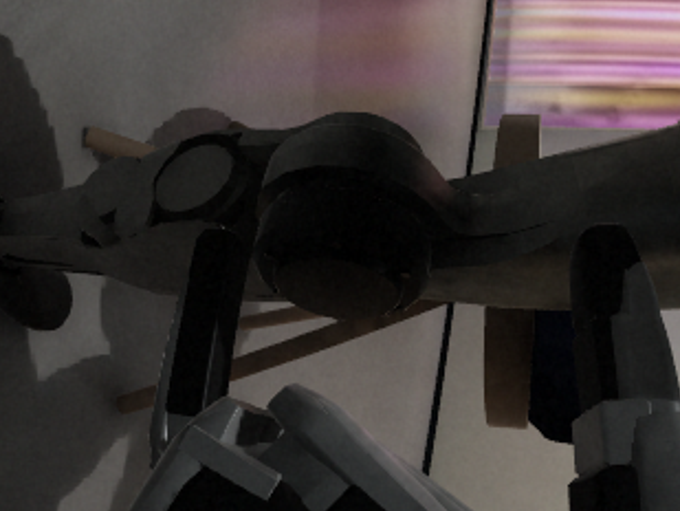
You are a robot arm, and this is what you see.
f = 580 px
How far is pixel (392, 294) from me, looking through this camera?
The camera depth at pixel (392, 294) is 276 millimeters.
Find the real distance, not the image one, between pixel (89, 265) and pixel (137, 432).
Straight-line distance, pixel (89, 265) to pixel (137, 432): 383 millimeters.
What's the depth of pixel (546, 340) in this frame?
Measured from the camera, pixel (546, 340) is 419 millimeters away.
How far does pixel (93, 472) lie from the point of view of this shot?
The camera sees pixel (93, 472) at a depth of 605 millimeters.
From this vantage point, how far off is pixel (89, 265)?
The distance between the lens and pixel (89, 265) is 381 millimeters.
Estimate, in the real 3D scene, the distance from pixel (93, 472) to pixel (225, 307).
Taking depth into account, pixel (93, 472) and pixel (225, 307) are 596 millimeters apart.
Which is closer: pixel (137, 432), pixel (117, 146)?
Depth-wise, of pixel (137, 432) and pixel (117, 146), the nearer is pixel (117, 146).
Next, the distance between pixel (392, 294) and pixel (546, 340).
distance from pixel (392, 294) to pixel (546, 340) is roughly 200 millimeters
